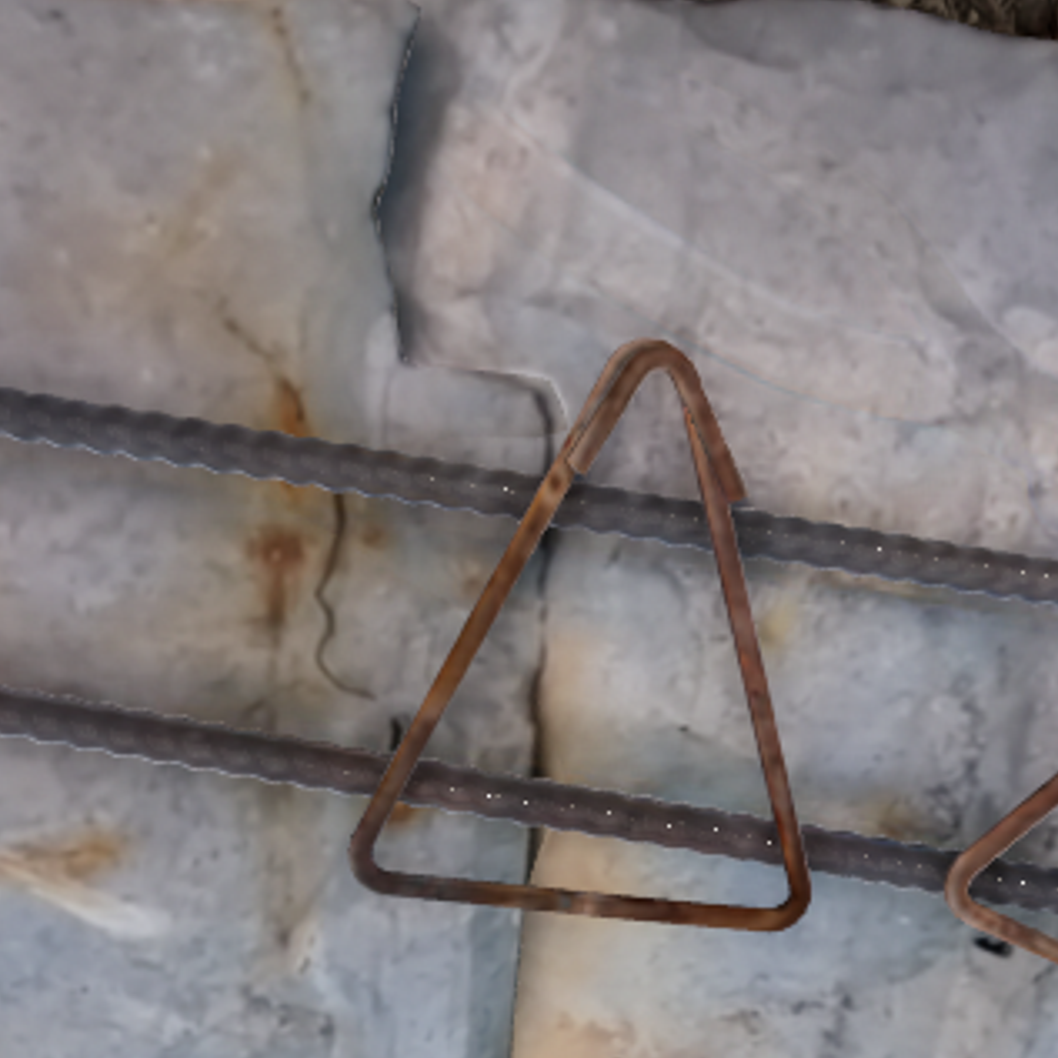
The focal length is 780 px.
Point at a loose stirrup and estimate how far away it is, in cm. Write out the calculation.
Pixel: (622, 388)
Edges: (575, 913), (632, 341)
Size in pixels = √((632 - 575)² + (913 - 341)²) = 575 px
Real size ≈ 13.0 cm
Depth = focal length · real size / size in pixels = 780 · 13.0 / 575 = 17.6 cm
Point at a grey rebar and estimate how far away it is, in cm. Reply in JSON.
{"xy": [312, 455], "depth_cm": 17.2}
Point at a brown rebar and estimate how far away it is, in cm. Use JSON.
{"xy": [338, 772], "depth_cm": 18.3}
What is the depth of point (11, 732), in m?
0.181
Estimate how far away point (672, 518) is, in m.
0.176
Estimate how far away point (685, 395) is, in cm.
16.6
